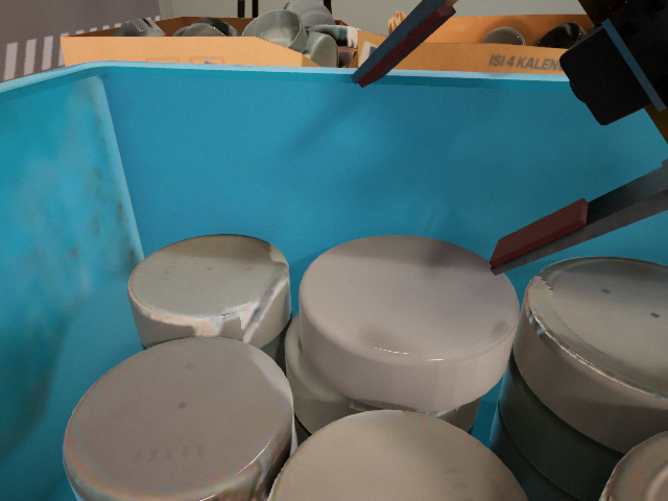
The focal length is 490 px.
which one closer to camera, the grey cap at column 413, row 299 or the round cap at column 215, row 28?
The grey cap.
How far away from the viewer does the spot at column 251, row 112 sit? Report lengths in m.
About 0.299 m.
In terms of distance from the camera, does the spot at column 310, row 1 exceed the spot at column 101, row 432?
Yes.
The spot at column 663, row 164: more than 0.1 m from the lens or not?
Yes.
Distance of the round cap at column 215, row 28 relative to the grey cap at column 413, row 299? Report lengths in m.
About 0.605 m.
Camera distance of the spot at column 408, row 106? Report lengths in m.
About 0.277 m.
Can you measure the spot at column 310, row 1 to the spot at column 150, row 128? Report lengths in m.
About 0.675 m.
